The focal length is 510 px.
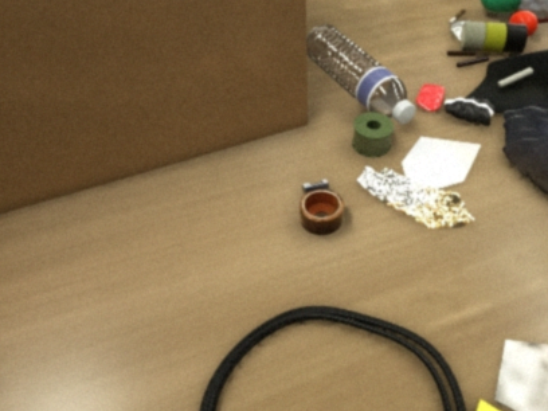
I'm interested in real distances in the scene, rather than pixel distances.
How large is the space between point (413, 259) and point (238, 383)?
21.0 cm

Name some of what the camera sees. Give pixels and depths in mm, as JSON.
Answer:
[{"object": "paper", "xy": [449, 160], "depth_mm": 613}]

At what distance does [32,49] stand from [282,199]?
279 mm

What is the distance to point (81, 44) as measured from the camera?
1.663ft

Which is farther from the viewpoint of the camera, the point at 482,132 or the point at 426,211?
the point at 482,132

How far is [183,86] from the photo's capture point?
0.57 m

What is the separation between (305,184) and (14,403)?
33.4 cm

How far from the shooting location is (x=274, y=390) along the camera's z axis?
17.35 inches

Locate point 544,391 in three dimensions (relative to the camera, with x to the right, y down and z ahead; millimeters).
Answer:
(232, 160, 414)

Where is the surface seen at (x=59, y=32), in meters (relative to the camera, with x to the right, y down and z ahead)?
(-0.191, -0.157, 0.493)

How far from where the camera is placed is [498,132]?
0.65 meters

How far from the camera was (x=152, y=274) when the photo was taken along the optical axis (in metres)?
0.53

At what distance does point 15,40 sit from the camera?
0.49 m

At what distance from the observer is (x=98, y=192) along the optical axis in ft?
2.01

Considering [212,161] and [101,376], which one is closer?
[101,376]

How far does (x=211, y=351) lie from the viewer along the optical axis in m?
0.47

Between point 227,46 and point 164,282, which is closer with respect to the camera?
point 164,282

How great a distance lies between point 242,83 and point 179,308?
26.1 cm
